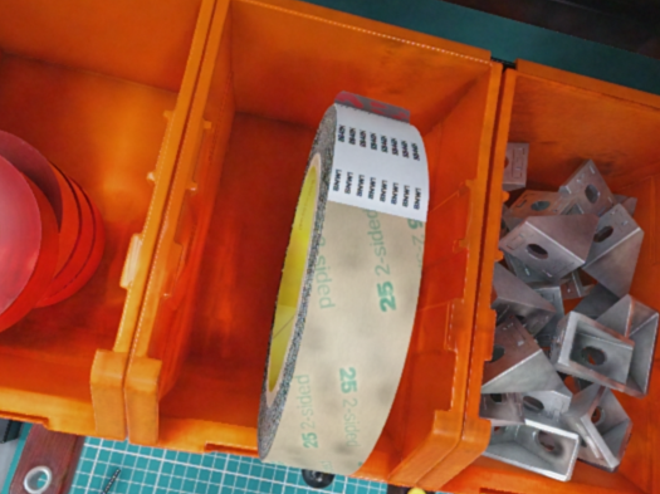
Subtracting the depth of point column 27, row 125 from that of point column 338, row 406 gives -98 mm.
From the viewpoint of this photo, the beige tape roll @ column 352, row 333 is 121 mm away.
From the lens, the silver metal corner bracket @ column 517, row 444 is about 223 mm away.
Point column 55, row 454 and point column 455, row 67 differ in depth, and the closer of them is point column 455, row 67.
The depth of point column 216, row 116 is 202 mm.
